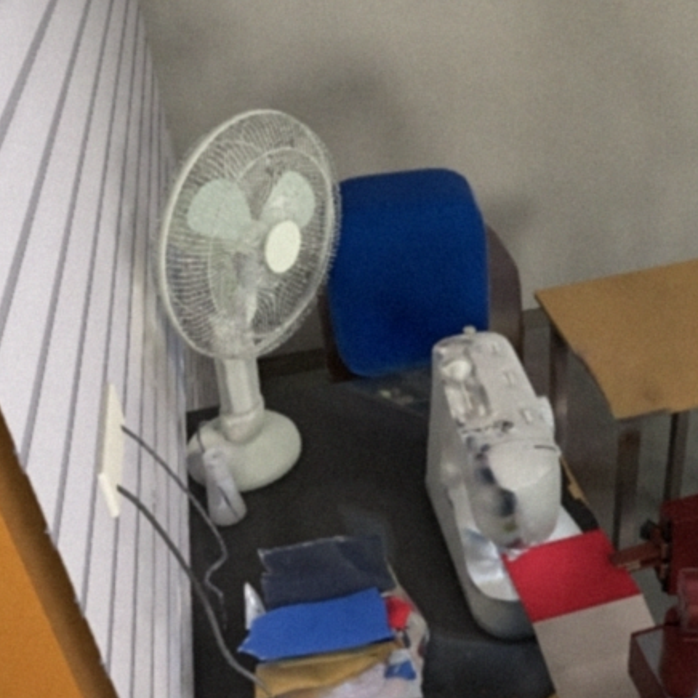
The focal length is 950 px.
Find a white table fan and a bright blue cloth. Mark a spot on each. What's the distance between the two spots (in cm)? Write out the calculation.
White table fan: pixel (196, 213), depth ≈ 134.9 cm
Bright blue cloth: pixel (293, 639), depth ≈ 118.6 cm
Difference in the image plane ≈ 57.7 cm
Depth difference = 134.9 - 118.6 = 16.3 cm
Total distance = √(difference in the image plane² + depth difference²) = √(57.7² + 16.3²) = 60.0 cm
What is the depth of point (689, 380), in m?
1.833
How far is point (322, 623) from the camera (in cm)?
120.0
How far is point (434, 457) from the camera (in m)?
1.517
